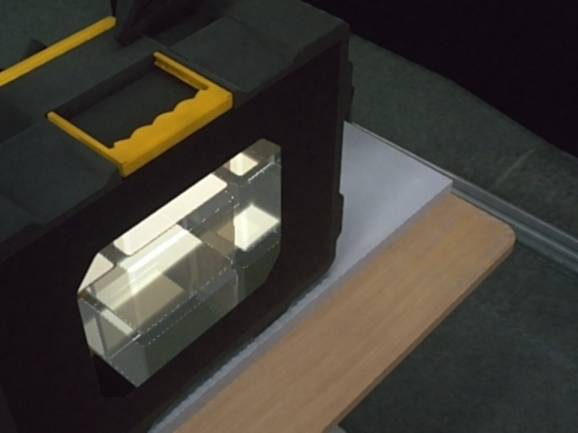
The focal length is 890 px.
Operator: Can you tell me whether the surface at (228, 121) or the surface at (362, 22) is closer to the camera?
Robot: The surface at (228, 121).
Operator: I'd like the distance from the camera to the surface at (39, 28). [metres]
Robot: 2.44 m.
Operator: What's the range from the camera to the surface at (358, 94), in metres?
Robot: 2.24 m.
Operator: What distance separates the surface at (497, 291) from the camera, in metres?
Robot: 1.77 m.
